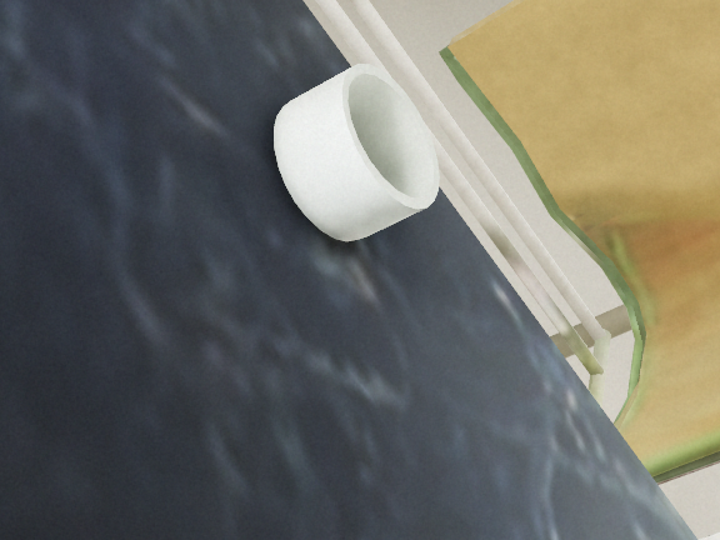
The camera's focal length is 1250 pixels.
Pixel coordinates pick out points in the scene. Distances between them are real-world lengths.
distance from pixel (371, 149) to pixel (406, 211)?

0.026 metres

Looking at this photo, what's the depth of pixel (645, 369)?

0.834 metres

What is the distance between the camera and pixel (679, 111)?

0.740 metres

does pixel (373, 214) sit closer to the lens than pixel (486, 29) does
True or false?

true

Work out whether pixel (371, 149) or pixel (574, 345) is the more distant one.

pixel (574, 345)

Looking at this photo, what's the depth of pixel (406, 211)?

0.239 metres

